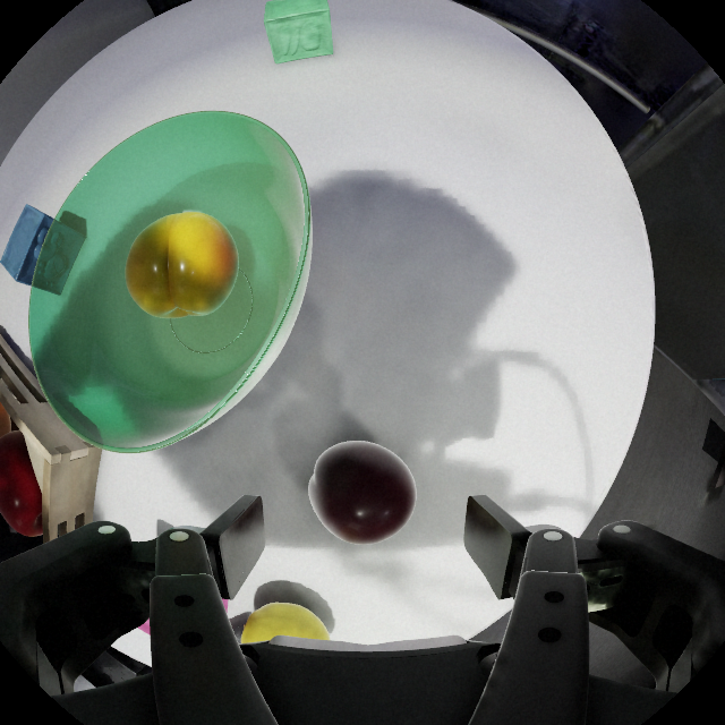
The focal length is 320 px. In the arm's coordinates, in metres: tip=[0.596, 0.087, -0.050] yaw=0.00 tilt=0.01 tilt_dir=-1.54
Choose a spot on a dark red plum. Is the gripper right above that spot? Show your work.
Dark red plum: at (346, 483)
Going straight down, the gripper lands at: (364, 501)
Gap right in the picture: about -0.008 m
Gap up in the picture: about 0.007 m
Picture right, in the arm's axes = (cos(yaw), sin(yaw)) = (cos(0.00), sin(0.00)) = (1.000, 0.000)
Picture up, in the arm's axes = (-sin(yaw), cos(yaw)) = (0.000, 1.000)
Move = gap right * picture right + gap up * picture up = -0.008 * (1.000, 0.000) + 0.007 * (0.000, 1.000) = (-0.008, 0.007) m
Goal = tip + move = (0.596, 0.087) + (-0.008, 0.007) = (0.588, 0.094) m
Distance to move = sqrt((-0.008)^2 + 0.007^2) = 0.011 m
Lined up (within 0.02 m)? 0.011 < 0.02, so yes
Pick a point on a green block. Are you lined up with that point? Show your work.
Green block: at (303, 18)
Going straight down, the gripper lands at: (364, 501)
Gap right in the picture: about -0.049 m
Gap up in the picture: about 0.338 m
Picture right, in the arm's axes = (cos(yaw), sin(yaw)) = (cos(0.00), sin(0.00)) = (1.000, 0.000)
Picture up, in the arm's axes = (-sin(yaw), cos(yaw)) = (0.000, 1.000)
Move = gap right * picture right + gap up * picture up = -0.049 * (1.000, 0.000) + 0.338 * (0.000, 1.000) = (-0.049, 0.338) m
Goal = tip + move = (0.596, 0.087) + (-0.049, 0.338) = (0.547, 0.425) m
Distance to move = sqrt((-0.049)^2 + 0.338^2) = 0.342 m
Lined up (within 0.02 m)? 0.342 >= 0.02, so no
